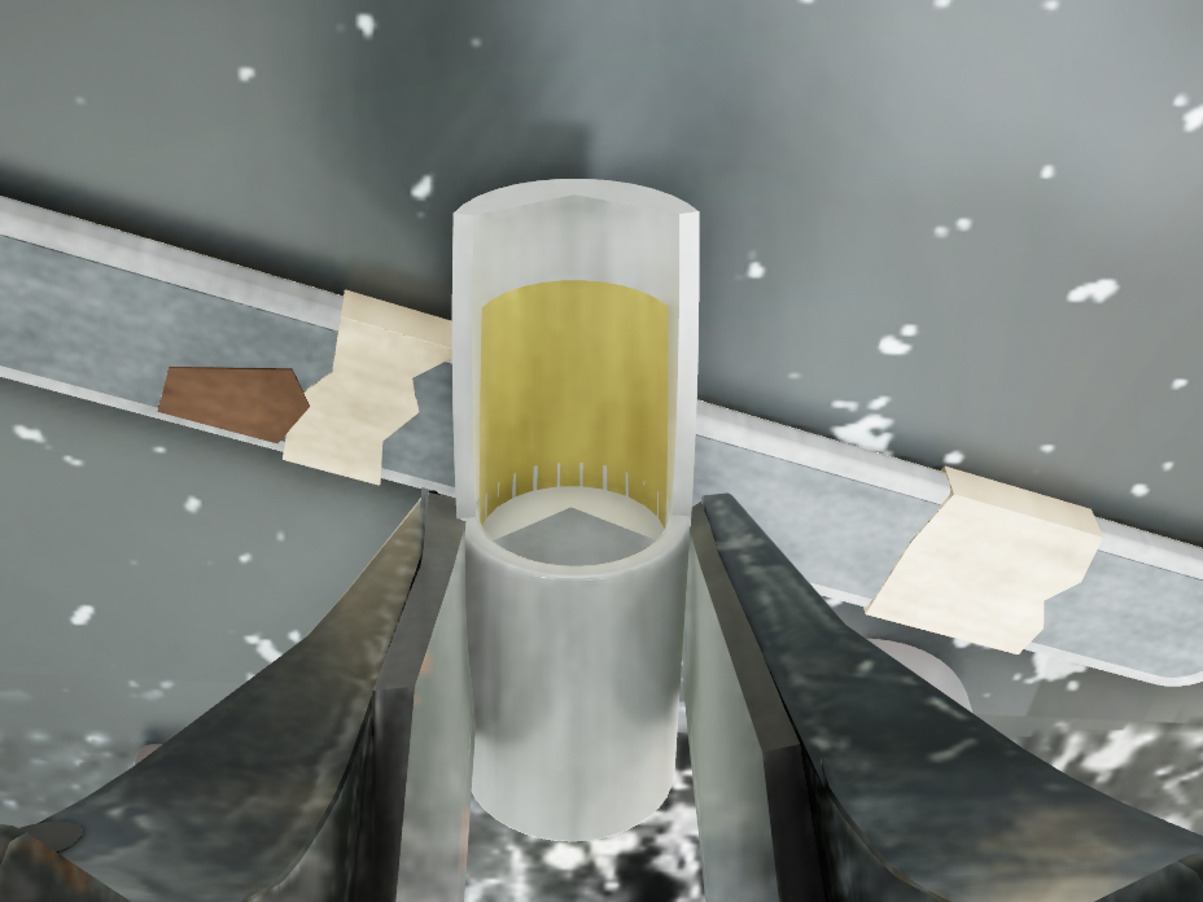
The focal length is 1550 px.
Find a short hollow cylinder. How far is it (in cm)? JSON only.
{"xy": [548, 561], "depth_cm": 15.2}
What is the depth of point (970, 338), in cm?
16.6
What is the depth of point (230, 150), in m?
0.151
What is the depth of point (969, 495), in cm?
17.4
